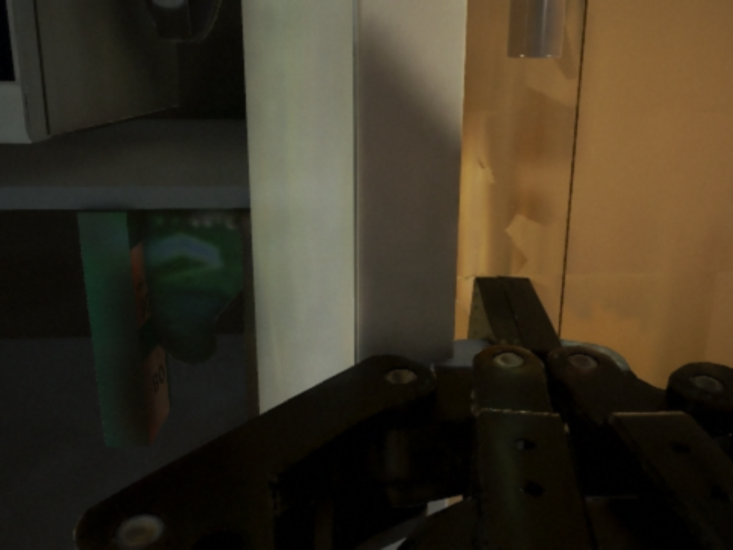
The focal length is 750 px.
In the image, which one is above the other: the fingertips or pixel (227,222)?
Pixel (227,222).
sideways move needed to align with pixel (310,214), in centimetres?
Left 4.2 centimetres.
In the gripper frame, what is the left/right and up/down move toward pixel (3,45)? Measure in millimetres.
Left 261 millimetres, then up 30 millimetres.
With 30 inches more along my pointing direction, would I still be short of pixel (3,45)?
Nope.
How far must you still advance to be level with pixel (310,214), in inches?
Approximately 0.8 inches.
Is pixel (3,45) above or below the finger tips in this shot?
Above.
